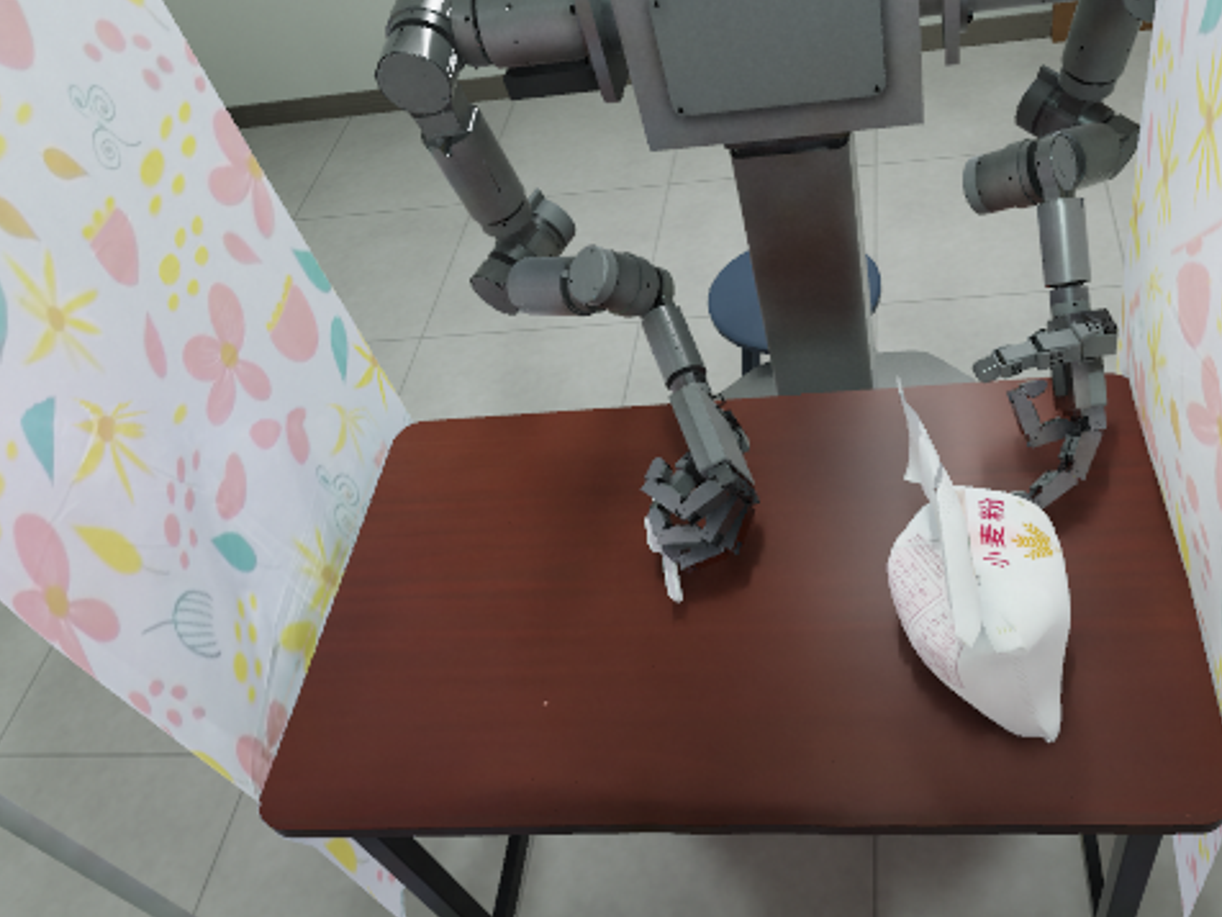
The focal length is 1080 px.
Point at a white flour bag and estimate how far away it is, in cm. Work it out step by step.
Location: (1015, 599)
Endpoints: (890, 556), (1065, 563)
Span in pixels = sqrt((1065 - 890)**2 + (563 - 556)**2) = 175 px
True span ~ 16.8 cm
Depth = focal length * true span / span in pixels = 1080 * 16.8 / 175 = 103.7 cm
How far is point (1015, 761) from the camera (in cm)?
106.3
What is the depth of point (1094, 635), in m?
1.14
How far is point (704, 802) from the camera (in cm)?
108.8
